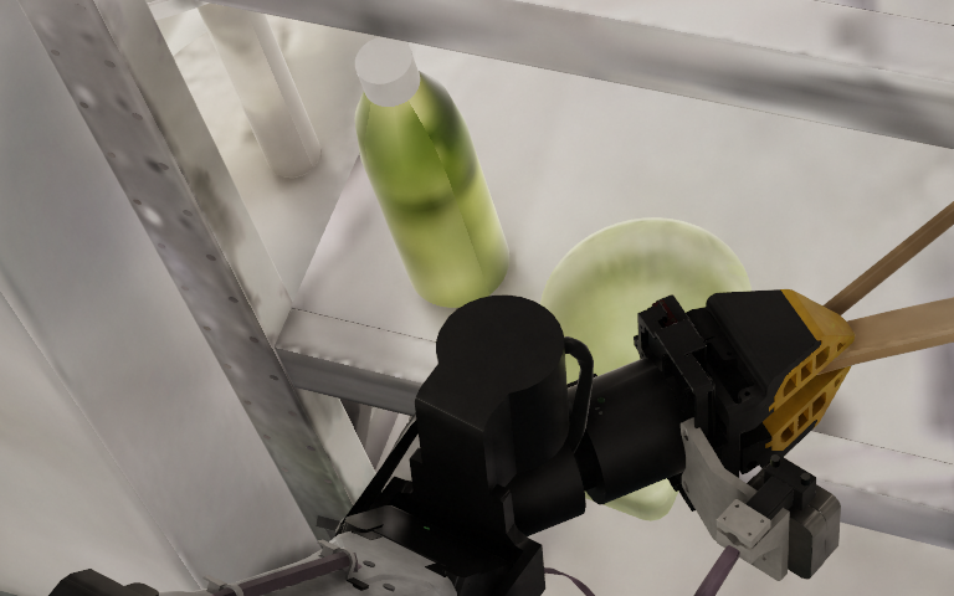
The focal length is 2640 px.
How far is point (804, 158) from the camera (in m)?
1.624
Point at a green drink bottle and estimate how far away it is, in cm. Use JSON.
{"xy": [452, 263], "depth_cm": 156.6}
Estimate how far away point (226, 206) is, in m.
1.520
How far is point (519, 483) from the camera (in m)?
1.203
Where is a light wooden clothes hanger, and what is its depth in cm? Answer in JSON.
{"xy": [891, 339], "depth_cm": 126.2}
